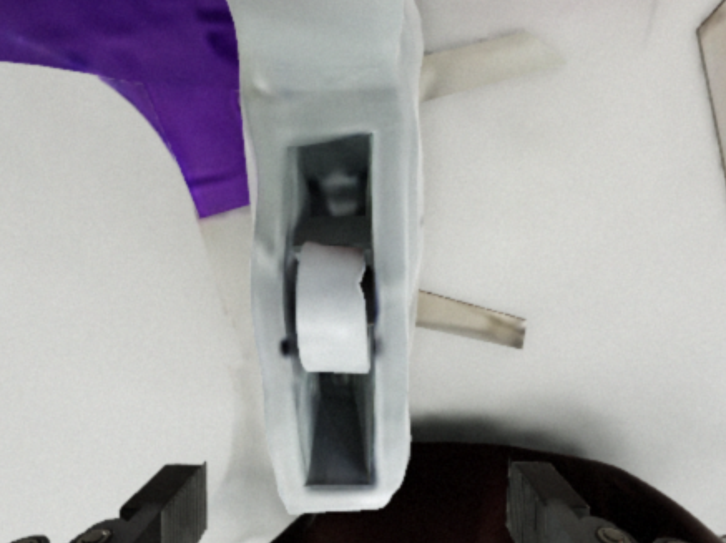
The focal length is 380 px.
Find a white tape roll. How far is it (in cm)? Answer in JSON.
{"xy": [339, 346], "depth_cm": 12.3}
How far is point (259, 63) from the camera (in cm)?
11.7
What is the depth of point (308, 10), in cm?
9.7
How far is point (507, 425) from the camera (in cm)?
26.5
